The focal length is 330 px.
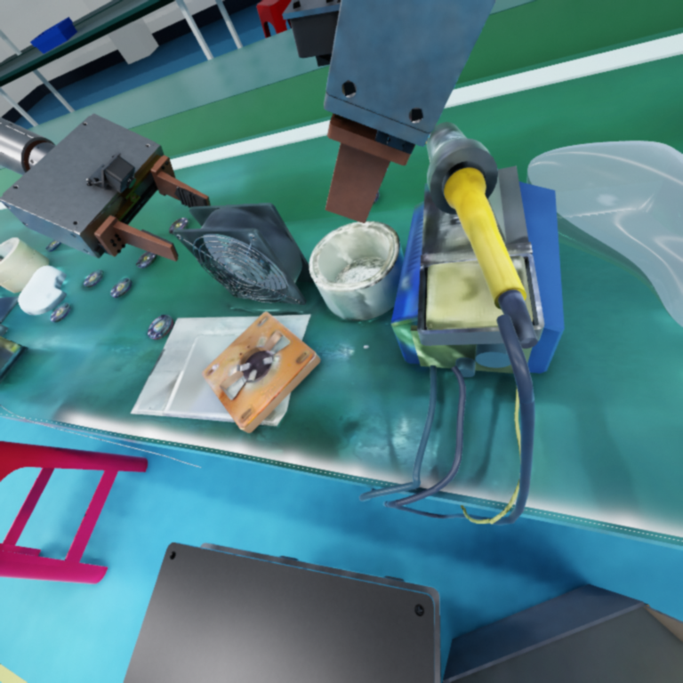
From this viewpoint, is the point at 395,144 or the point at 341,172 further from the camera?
the point at 341,172

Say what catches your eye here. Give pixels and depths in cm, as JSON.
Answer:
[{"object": "yellow soldering iron", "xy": [464, 185], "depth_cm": 19.4}, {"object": "black fan", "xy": [239, 231], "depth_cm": 32.4}, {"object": "round open container", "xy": [340, 271], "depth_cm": 41.8}, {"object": "orange fixture board", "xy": [267, 342], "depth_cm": 38.2}, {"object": "white curved slab", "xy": [31, 299], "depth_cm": 61.9}, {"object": "red stool", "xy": [70, 569], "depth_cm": 94.6}]

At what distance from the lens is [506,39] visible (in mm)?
577

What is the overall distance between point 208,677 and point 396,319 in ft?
1.966

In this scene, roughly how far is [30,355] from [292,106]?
69.6 centimetres

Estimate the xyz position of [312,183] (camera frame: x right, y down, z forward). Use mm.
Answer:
(-47, -258, 546)

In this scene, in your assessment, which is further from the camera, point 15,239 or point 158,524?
point 158,524

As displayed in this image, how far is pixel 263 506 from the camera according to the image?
96.9cm

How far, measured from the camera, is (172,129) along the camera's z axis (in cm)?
90.2

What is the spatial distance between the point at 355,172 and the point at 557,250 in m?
0.177

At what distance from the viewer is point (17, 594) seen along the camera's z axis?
108.6cm

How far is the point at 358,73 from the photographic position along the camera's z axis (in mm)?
118

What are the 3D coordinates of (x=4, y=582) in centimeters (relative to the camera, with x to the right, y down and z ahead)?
(-113.7, 81.3, 112.5)

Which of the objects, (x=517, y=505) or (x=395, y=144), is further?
(x=517, y=505)

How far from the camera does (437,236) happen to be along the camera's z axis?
0.892 ft

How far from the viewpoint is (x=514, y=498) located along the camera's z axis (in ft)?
0.785

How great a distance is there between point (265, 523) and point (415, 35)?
1064 mm

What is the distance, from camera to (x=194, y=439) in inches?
14.42
